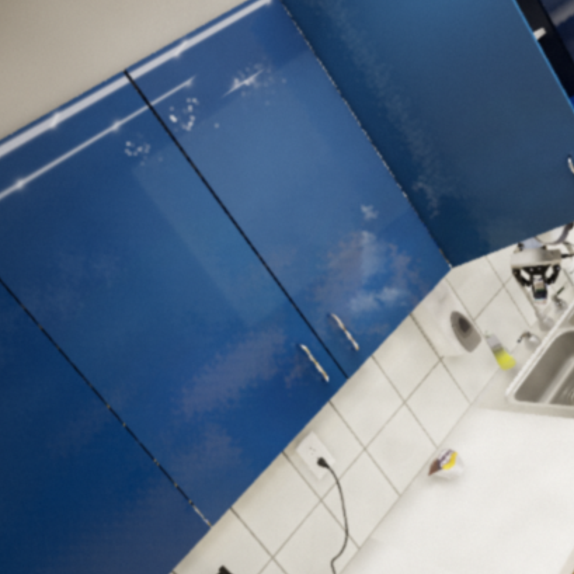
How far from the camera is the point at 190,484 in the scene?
1.316 metres

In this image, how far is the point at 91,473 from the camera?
1231 millimetres

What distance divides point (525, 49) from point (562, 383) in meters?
1.258

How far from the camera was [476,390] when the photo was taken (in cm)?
218.2

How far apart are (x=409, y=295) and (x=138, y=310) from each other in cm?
67.8

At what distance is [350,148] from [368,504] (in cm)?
106.3

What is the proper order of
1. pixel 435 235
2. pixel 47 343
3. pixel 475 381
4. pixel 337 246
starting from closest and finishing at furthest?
1. pixel 47 343
2. pixel 337 246
3. pixel 435 235
4. pixel 475 381

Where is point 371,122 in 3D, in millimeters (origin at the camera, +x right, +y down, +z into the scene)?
(210, -406, 1569)

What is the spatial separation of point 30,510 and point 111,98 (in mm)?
782

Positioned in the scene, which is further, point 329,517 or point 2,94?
point 329,517

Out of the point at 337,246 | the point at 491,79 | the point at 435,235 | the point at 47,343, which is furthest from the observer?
the point at 435,235

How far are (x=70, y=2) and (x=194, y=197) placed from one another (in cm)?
45.3

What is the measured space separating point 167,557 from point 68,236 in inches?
25.38

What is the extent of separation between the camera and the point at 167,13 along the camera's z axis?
1.391m

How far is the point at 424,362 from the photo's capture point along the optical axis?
208.6 cm

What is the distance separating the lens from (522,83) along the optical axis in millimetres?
1356

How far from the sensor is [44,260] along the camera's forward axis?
48.08 inches

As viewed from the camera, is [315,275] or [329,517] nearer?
[315,275]

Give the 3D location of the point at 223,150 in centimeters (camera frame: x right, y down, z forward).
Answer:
(-13.5, -29.7, 140.5)

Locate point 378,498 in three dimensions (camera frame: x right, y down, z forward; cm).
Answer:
(27.9, 63.8, 195.9)

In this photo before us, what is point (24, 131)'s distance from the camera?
4.009 ft

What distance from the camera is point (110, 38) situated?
1.328m

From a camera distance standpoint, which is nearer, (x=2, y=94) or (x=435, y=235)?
(x=2, y=94)
